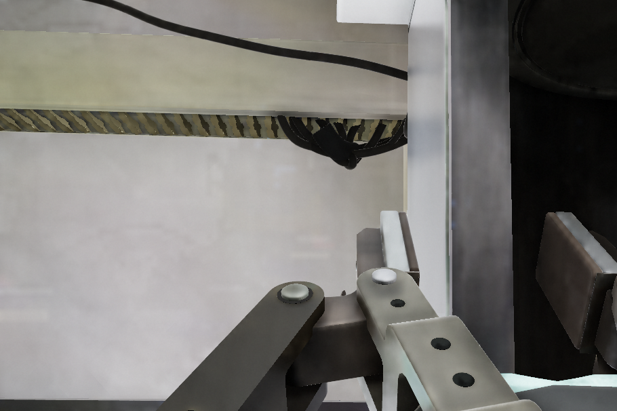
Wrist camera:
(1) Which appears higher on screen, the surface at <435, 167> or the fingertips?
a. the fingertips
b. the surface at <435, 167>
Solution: b
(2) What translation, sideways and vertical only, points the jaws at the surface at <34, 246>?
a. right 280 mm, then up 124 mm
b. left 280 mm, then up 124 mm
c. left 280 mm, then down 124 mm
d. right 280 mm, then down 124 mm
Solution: c
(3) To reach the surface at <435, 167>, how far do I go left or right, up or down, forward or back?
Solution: left 8 mm, then up 14 mm, then forward 24 mm
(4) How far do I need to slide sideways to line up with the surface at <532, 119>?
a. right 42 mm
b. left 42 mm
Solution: a
